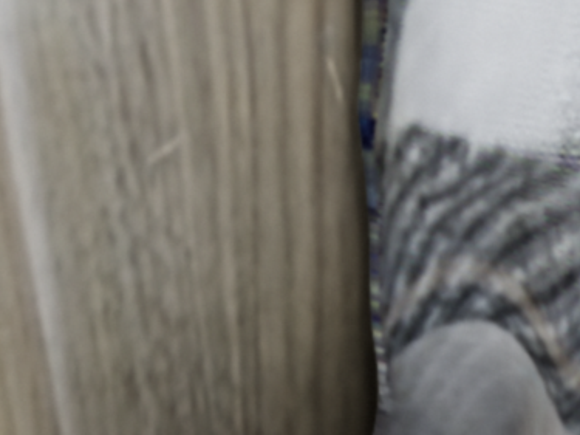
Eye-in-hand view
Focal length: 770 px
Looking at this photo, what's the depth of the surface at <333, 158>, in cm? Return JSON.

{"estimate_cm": 15.8}

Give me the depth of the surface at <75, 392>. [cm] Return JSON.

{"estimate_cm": 15.8}

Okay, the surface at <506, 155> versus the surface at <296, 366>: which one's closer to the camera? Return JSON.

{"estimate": "surface at <506, 155>"}

